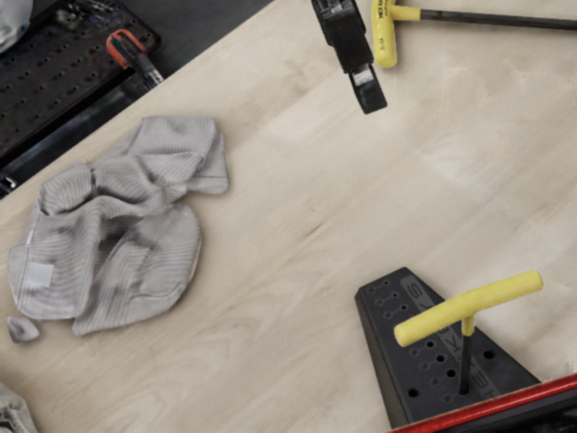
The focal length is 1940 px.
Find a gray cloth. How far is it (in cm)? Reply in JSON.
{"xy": [100, 221], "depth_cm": 174.1}
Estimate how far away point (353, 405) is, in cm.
170.4
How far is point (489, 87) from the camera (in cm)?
190.6
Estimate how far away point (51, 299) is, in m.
1.73
